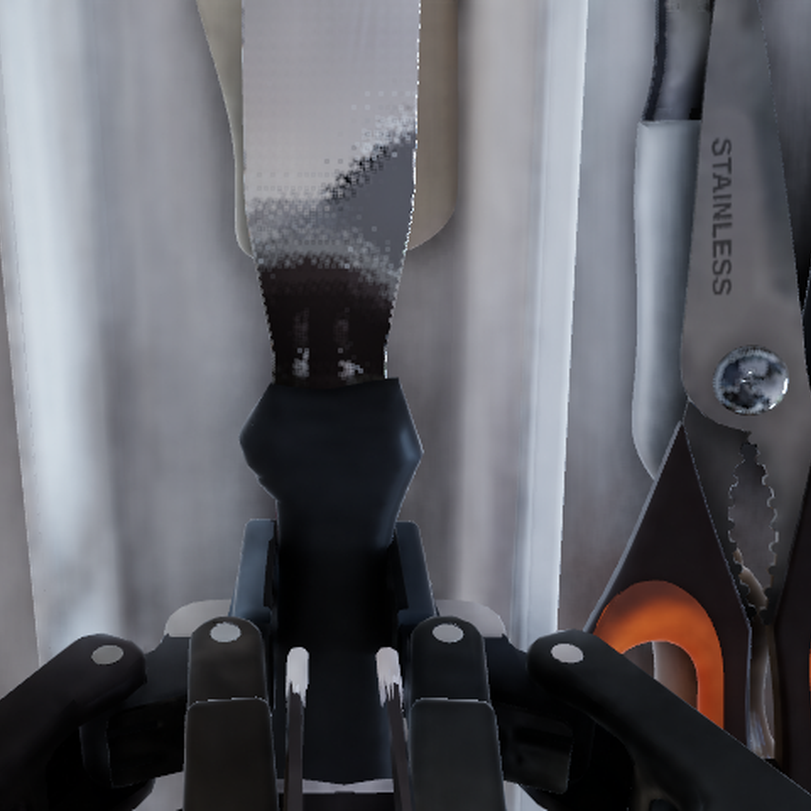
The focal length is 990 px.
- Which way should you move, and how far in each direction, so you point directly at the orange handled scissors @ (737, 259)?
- Right by 8.2 cm and up by 6.1 cm
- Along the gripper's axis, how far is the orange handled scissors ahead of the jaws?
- Approximately 1.6 cm
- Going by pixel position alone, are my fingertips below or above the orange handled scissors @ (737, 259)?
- Below
